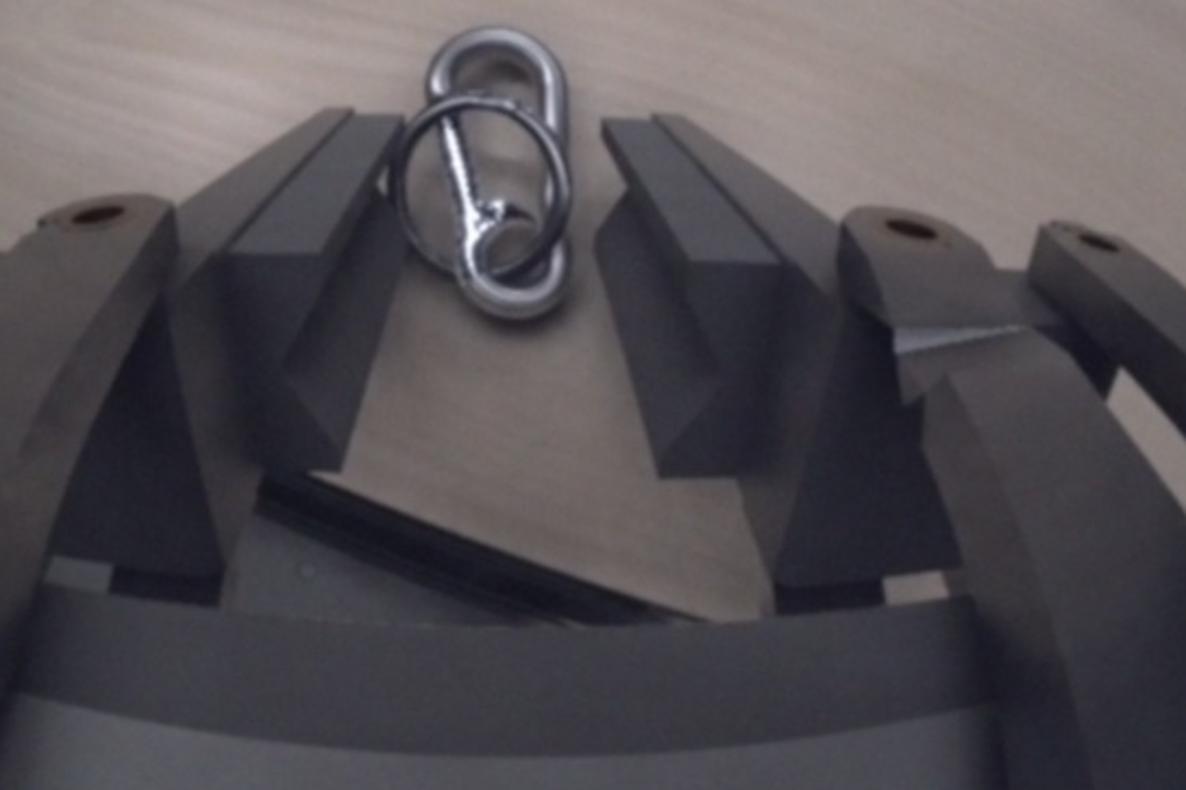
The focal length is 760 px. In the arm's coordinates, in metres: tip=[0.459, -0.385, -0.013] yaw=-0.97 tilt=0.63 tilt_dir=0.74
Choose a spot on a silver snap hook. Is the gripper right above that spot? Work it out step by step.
Silver snap hook: pixel (438, 88)
Where the gripper would land: (508, 209)
Gap right in the picture ≈ -0.011 m
Gap up in the picture ≈ 0.017 m
Picture right, in the arm's axes = (cos(yaw), sin(yaw)) = (cos(-0.97), sin(-0.97)) = (0.565, -0.825)
Picture up, in the arm's axes = (-sin(yaw), cos(yaw)) = (0.825, 0.565)
Move = gap right × picture right + gap up × picture up = -0.011 × (0.565, -0.825) + 0.017 × (0.825, 0.565) = (0.008, 0.019) m
Goal = tip + move = (0.459, -0.385) + (0.008, 0.019) = (0.467, -0.366) m
Distance to move = √(0.008² + 0.019²) = 0.021 m
Lined up (within 0.02 m)? 0.021 ≥ 0.02, so no
